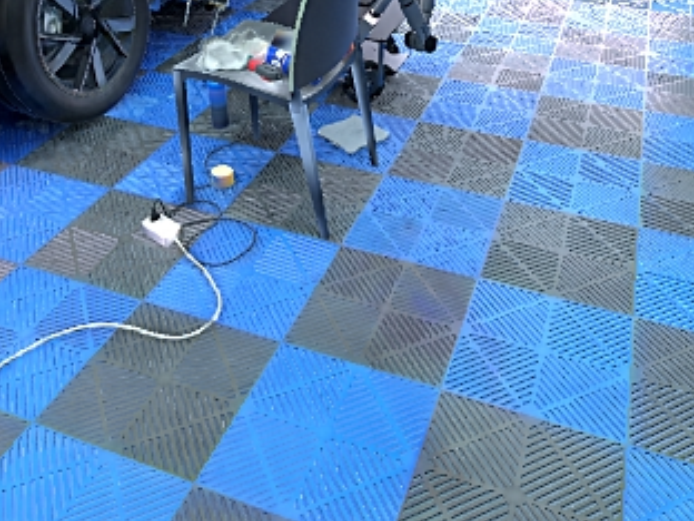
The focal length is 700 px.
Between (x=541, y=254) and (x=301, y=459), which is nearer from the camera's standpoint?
(x=301, y=459)

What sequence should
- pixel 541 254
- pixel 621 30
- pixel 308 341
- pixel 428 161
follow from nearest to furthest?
1. pixel 308 341
2. pixel 541 254
3. pixel 428 161
4. pixel 621 30

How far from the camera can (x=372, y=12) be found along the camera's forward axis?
7.090 feet

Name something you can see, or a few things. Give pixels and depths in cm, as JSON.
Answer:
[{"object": "white power strip", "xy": [152, 228], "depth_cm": 202.2}, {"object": "dark chair", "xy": [316, 52], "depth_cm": 175.6}]

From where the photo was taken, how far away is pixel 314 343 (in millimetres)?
1729

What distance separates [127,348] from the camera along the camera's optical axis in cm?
172.3

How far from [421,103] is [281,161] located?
0.674 metres

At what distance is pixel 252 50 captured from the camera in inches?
75.31

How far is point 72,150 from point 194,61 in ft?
2.383

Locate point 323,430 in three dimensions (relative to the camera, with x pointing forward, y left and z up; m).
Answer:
(1.540, 0.050, -0.351)

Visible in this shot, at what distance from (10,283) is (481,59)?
2.116 m

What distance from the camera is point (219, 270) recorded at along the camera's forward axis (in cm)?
193.2

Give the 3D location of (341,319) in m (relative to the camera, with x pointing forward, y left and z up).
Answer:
(1.794, 0.014, -0.139)

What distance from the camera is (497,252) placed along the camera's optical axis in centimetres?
198.9

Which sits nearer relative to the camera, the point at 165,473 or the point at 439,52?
the point at 165,473

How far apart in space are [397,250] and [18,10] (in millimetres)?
1384

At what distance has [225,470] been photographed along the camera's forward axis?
146.9cm

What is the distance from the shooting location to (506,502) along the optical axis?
1417 mm
